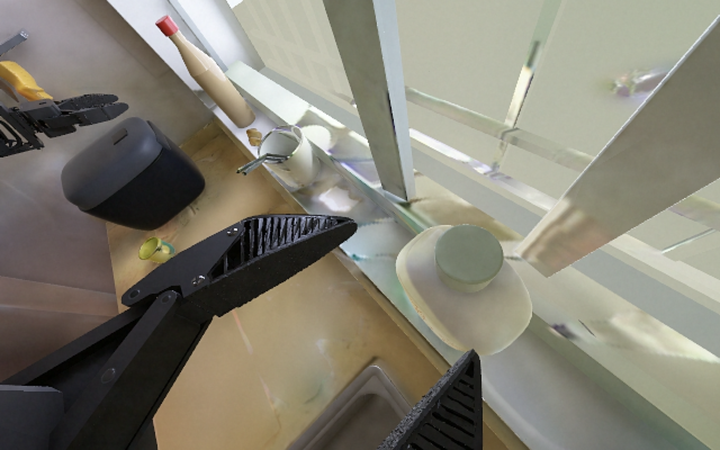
- the tan bottle located at (199, 71) distance from lens: 51.5 cm
- the white mug located at (299, 163) depth: 42.7 cm
- depth to point (322, 218): 11.6 cm
- point (104, 107) distance from lens: 49.2 cm
- nearer of point (109, 198) and point (326, 218): Point (326, 218)
